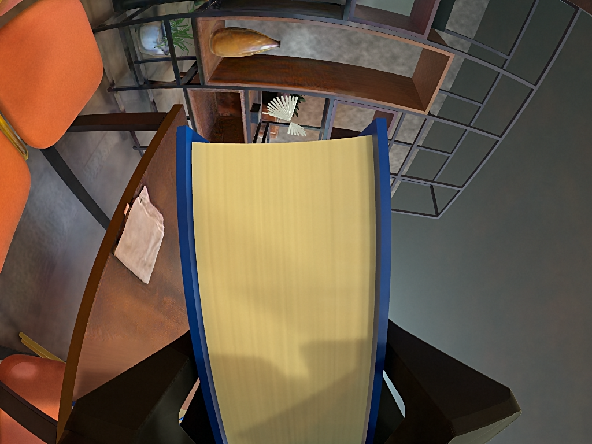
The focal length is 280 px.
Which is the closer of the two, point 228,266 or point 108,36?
point 228,266

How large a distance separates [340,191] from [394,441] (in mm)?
68

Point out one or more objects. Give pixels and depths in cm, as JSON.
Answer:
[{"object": "tall amber vase", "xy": [245, 44], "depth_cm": 110.2}, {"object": "white fan sculpture", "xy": [288, 114], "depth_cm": 156.3}, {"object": "folded cloth", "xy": [134, 249], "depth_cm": 58.6}]

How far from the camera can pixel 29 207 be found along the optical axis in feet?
2.729

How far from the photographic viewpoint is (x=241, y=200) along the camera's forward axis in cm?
6.4

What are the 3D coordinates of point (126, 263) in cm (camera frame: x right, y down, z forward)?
(-38.6, 9.6, 55.3)

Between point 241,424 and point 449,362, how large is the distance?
0.202ft

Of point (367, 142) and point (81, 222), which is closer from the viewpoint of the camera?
point (367, 142)

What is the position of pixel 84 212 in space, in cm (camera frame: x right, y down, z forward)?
(-117.6, -5.3, 124.2)

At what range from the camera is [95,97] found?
1143 mm

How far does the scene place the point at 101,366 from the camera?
1.471 ft

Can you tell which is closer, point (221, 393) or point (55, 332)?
point (221, 393)

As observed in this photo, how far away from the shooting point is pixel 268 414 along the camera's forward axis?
0.068 meters

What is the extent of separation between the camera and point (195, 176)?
0.063 meters

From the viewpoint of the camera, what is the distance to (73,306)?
1.165 m

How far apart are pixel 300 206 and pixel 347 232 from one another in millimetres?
13

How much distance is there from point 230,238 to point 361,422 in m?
0.068

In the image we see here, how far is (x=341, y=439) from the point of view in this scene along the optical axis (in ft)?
0.227
